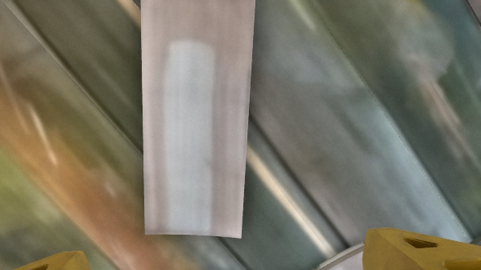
Is the bamboo scrap at pixel 204,54 left or right of the gripper, and by how much, in centimetres? Reply in plain English. Taken left-right from the claw, the bamboo scrap at pixel 204,54 is located 0.5 centimeters to the left.
How far must the fingertips go to be at the surface at 396,112, in centimetres? Reply in plain English. The gap from the gripper tips to the surface at 396,112 is around 11.0 centimeters.
Which direction, left or right, aligns the end effector with the surface at 307,214? Reply in plain English. In this image, the surface at 307,214 sits on the gripper's right.
What is the distance that the fingertips are from the surface at 431,51, in centimetres? Reply in plain English. The gap between the jaw tips and the surface at 431,51 is about 12.6 centimeters.
For this image, determine the depth of the bamboo scrap at pixel 204,54. Answer in centimetres. Reply in plain English. From the viewpoint of this photo, the bamboo scrap at pixel 204,54 is 14.7 centimeters away.
From this vantage point, how far off is the surface at 307,214, in centimetres? Reply in plain English. The distance from the camera to the surface at 307,214 is 17.5 centimeters.
